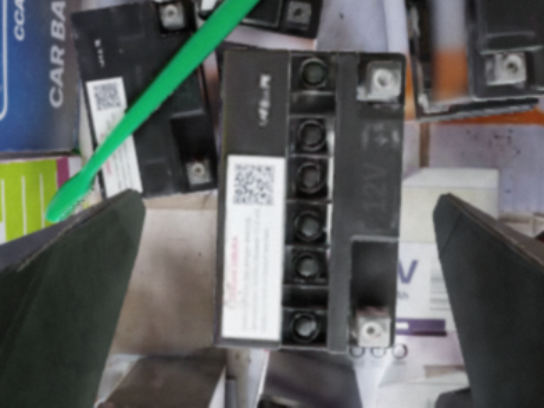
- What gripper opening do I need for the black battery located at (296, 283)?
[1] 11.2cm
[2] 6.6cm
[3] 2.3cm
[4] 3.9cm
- 2
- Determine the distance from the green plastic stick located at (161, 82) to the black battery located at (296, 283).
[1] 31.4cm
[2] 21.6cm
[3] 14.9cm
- 3
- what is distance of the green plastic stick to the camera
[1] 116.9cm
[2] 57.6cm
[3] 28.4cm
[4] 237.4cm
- 3
